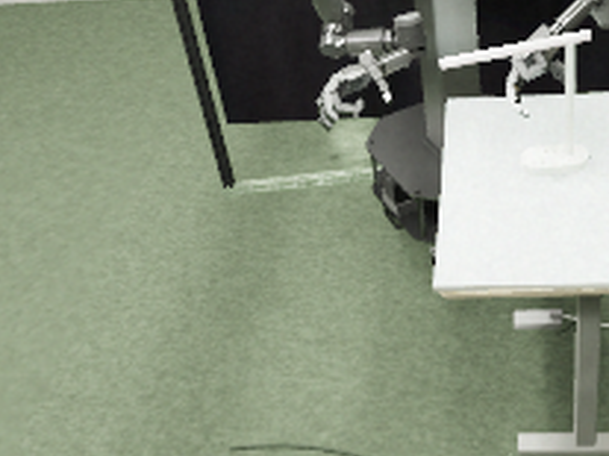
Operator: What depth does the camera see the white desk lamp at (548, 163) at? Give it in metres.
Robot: The camera is 2.43 metres from the white desk lamp at (548, 163).
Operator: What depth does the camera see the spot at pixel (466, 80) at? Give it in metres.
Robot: The camera is 2.87 metres from the spot at pixel (466, 80).
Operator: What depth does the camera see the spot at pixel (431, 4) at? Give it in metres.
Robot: The camera is 2.69 metres from the spot at pixel (431, 4).
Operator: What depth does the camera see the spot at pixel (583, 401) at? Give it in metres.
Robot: The camera is 2.42 metres from the spot at pixel (583, 401).
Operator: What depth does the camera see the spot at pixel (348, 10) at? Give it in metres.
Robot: The camera is 2.72 metres from the spot at pixel (348, 10).
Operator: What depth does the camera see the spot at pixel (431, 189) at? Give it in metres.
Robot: The camera is 2.91 metres from the spot at pixel (431, 189).
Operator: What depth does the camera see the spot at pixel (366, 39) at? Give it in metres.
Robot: It's about 2.61 metres away.
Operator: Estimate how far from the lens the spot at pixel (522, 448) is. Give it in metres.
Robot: The camera is 2.57 metres from the spot at pixel (522, 448).
